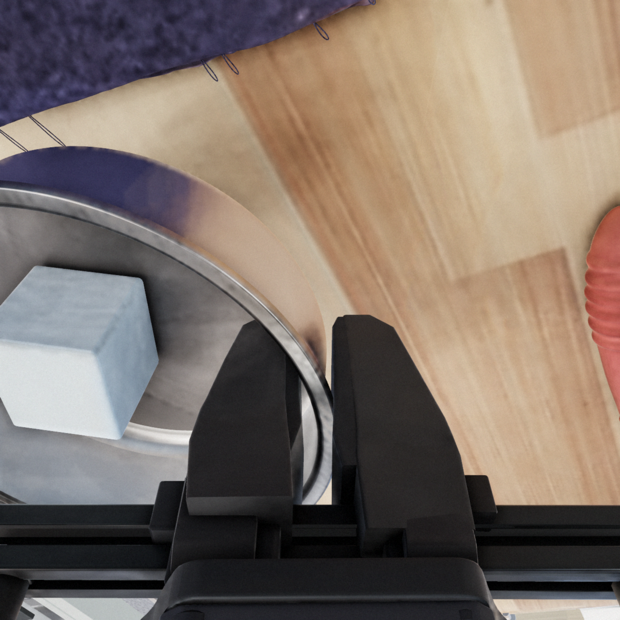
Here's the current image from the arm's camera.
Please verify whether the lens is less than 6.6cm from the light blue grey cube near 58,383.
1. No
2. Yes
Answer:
1. No
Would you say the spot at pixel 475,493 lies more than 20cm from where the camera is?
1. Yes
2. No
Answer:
2. No
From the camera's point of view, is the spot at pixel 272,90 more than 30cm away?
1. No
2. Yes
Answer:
1. No
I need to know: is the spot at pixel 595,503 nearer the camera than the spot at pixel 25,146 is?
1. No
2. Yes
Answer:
1. No
